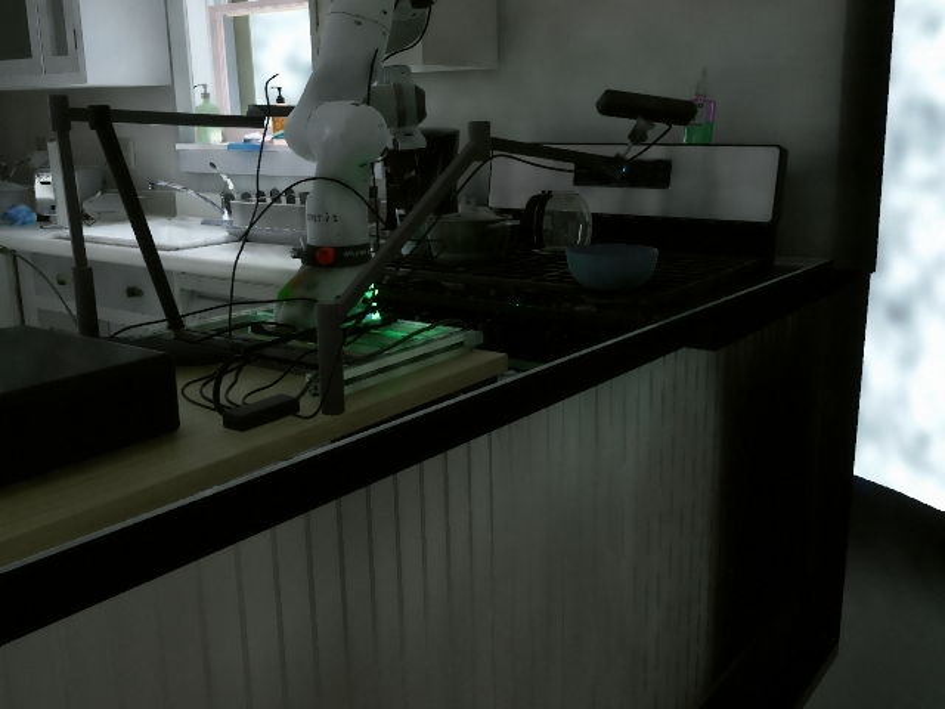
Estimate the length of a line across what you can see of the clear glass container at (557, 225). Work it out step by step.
Real size ≈ 14.3 cm
Edges: (557, 190), (557, 253)
Apparent size = 253 - 190 = 63 px
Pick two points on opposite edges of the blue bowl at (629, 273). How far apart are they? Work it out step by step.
Real size ≈ 15.7 cm
Edges: (568, 266), (655, 266)
Apparent size = 655 - 568 = 87 px
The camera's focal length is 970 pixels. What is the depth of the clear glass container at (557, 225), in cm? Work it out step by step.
Depth = focal length × real size / apparent size = 970 × 14.3 / 63 = 220.2 cm
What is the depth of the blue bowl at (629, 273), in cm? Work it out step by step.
Depth = focal length × real size / apparent size = 970 × 15.7 / 87 = 175.0 cm
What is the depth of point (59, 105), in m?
1.640
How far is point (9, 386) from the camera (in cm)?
112.6
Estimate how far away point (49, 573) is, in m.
0.721
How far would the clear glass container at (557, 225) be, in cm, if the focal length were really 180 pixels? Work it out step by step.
Depth = focal length × real size / apparent size = 180 × 14.3 / 63 = 40.9 cm
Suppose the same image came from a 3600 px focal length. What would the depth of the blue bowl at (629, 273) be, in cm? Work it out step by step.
Depth = focal length × real size / apparent size = 3600 × 15.7 / 87 = 649.7 cm
